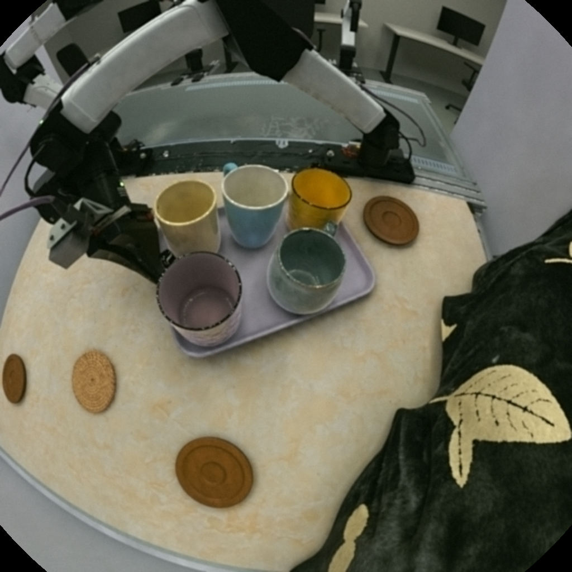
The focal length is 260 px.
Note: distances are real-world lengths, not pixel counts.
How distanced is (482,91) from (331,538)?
952mm

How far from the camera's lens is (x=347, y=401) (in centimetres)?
32.2

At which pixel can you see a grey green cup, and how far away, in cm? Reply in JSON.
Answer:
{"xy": [303, 272], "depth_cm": 37.2}

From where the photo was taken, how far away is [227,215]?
0.326 m

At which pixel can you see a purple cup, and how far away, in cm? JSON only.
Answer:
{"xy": [215, 292], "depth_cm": 33.6}

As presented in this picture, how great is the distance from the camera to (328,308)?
1.125 ft

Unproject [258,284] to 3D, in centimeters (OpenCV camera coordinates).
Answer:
(-3.8, -0.2, 35.8)

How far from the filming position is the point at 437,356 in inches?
13.45

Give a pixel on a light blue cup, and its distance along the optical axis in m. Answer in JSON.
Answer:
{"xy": [261, 195], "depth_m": 0.364}

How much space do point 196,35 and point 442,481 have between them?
0.442m

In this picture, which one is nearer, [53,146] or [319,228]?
[53,146]

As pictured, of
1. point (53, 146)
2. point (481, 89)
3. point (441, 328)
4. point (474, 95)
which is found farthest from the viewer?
point (474, 95)

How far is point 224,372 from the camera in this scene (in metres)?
0.339

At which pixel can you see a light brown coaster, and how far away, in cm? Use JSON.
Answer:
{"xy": [91, 382], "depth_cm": 31.8}

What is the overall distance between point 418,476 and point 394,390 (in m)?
0.158

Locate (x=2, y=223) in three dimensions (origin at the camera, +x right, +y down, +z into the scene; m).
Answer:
(-0.771, -0.169, 0.372)

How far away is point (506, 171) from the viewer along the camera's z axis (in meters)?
0.379

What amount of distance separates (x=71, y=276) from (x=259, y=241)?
409 mm

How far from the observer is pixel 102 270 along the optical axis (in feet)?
1.322

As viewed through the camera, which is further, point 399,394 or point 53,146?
point 399,394

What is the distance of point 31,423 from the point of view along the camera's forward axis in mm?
277
